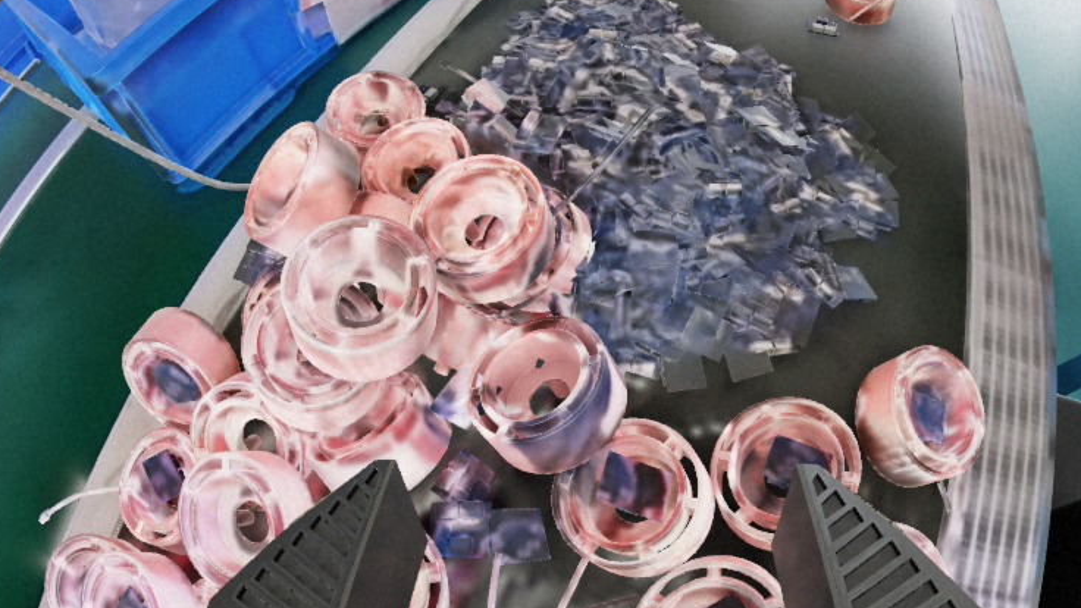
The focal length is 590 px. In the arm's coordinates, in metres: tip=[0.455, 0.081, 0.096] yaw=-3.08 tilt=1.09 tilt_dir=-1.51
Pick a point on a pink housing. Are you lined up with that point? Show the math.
Pink housing: pixel (924, 397)
Spot straight below the gripper: (608, 533)
Error right in the picture: about 0.130 m
Error up in the picture: about 0.046 m
Picture right, in the arm's axes = (cos(yaw), sin(yaw)) = (cos(-3.08), sin(-3.08)) = (-0.998, -0.062)
Picture up, in the arm's axes = (-sin(yaw), cos(yaw)) = (0.062, -0.998)
Move = error right * picture right + error up * picture up = 0.130 * (-0.998, -0.062) + 0.046 * (0.062, -0.998) = (-0.127, -0.054) m
Target = tip + move = (0.455, 0.081) + (-0.127, -0.054) = (0.328, 0.027) m
Length of the move = sqrt((-0.127)^2 + (-0.054)^2) = 0.138 m
Lined up (within 0.02 m)? 0.138 >= 0.02, so no
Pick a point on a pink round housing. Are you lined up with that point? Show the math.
Pink round housing: pixel (320, 166)
Spot straight below the gripper: (608, 533)
Error right in the picture: about -0.113 m
Error up in the picture: about 0.120 m
Picture right, in the arm's axes = (cos(yaw), sin(yaw)) = (cos(-3.08), sin(-3.08)) = (-0.998, -0.062)
Picture up, in the arm's axes = (-sin(yaw), cos(yaw)) = (0.062, -0.998)
Move = error right * picture right + error up * picture up = -0.113 * (-0.998, -0.062) + 0.120 * (0.062, -0.998) = (0.120, -0.113) m
Target = tip + move = (0.455, 0.081) + (0.120, -0.113) = (0.575, -0.032) m
Length of the move = sqrt(0.120^2 + (-0.113)^2) = 0.165 m
Lined up (within 0.02 m)? 0.165 >= 0.02, so no
